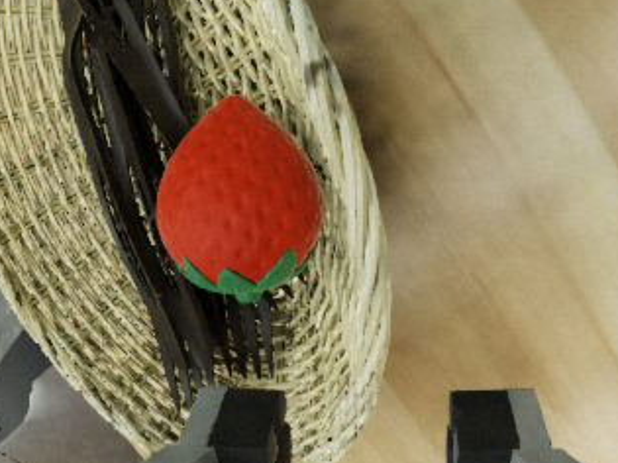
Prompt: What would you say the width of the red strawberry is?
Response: 1.8 inches

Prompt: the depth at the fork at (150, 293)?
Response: 7.1 inches

